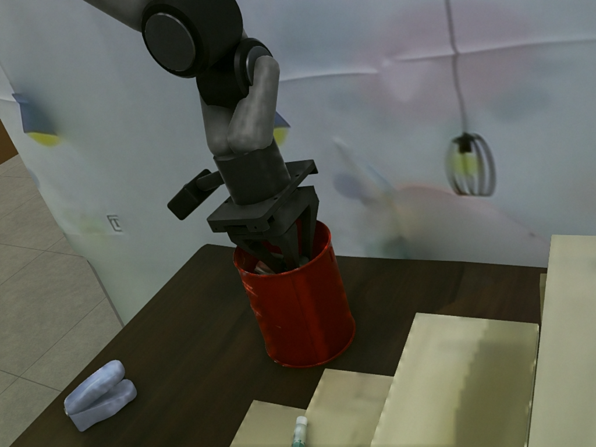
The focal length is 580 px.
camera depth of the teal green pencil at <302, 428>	36.1 cm
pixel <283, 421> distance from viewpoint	44.7 cm
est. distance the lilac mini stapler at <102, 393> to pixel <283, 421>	22.4 cm
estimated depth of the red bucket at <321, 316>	55.4 cm
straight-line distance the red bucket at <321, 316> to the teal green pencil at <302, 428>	19.7 cm
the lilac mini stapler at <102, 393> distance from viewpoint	57.7 cm
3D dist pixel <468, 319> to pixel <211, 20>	28.6 cm
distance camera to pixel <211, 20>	44.0 cm
